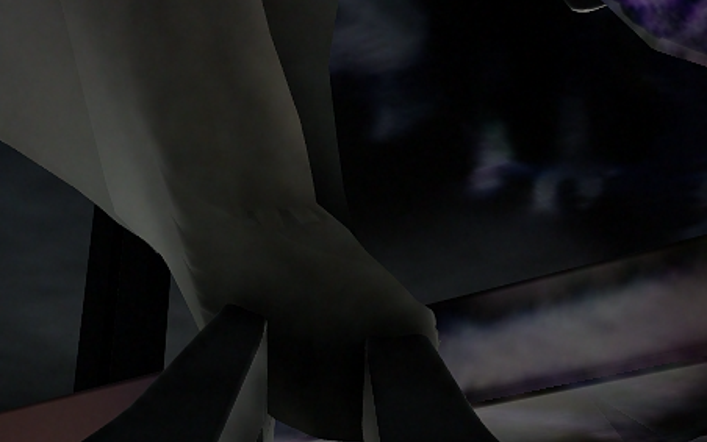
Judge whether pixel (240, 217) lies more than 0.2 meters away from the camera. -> No
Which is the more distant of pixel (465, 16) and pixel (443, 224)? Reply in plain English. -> Looks like pixel (443, 224).
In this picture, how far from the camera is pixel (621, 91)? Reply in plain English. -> It's about 1.5 meters away.
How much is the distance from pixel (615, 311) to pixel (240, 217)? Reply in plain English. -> About 0.2 meters, straight-line.
